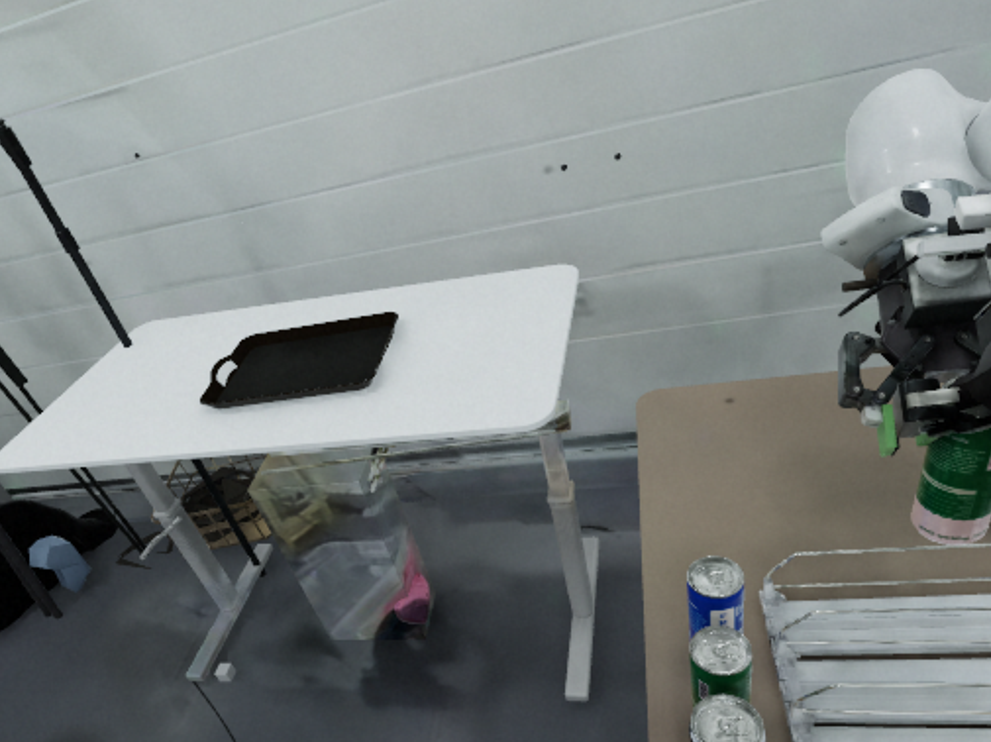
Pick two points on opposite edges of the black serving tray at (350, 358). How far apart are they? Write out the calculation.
True size ≈ 39.0 cm
Edge pixels: (210, 377), (386, 349)
Size in pixels = √((386 − 210)² + (377 − 349)²) = 178 px
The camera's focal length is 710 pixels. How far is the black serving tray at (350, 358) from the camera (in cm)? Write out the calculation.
Depth = focal length × true size ÷ size in pixels = 710 × 39.0 ÷ 178 = 155.6 cm
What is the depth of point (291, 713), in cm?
195.3
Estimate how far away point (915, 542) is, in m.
0.81
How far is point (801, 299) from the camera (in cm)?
202.3
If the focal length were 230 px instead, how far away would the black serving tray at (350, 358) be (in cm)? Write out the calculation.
Depth = focal length × true size ÷ size in pixels = 230 × 39.0 ÷ 178 = 50.4 cm
